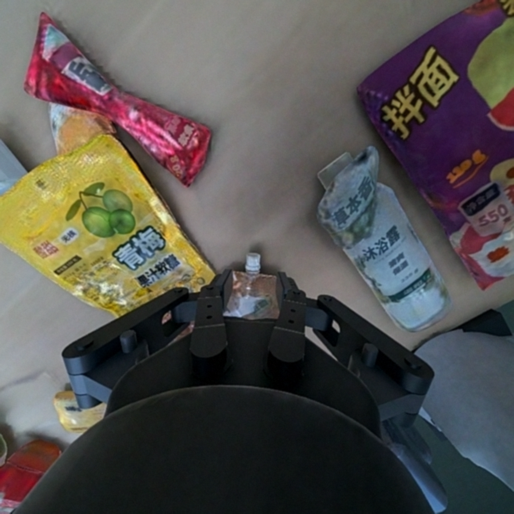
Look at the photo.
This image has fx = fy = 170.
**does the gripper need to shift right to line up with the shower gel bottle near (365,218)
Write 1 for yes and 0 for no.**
1

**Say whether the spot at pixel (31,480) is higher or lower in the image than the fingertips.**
Lower.

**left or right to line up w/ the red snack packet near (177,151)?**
Left.

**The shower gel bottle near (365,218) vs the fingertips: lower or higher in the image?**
Higher.

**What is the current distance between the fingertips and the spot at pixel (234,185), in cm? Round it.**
12 cm.

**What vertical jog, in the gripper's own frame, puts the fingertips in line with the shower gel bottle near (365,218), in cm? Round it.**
Up by 5 cm.

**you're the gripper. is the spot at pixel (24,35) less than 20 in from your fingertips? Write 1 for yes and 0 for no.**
1

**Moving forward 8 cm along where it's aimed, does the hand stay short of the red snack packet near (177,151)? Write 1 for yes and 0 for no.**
0

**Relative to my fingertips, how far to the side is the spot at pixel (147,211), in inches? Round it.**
Left by 5 in.

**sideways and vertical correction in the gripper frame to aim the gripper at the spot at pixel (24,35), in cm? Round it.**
Left by 23 cm / up by 23 cm.

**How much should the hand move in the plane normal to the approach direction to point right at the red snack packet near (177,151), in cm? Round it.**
Left by 8 cm / up by 12 cm.

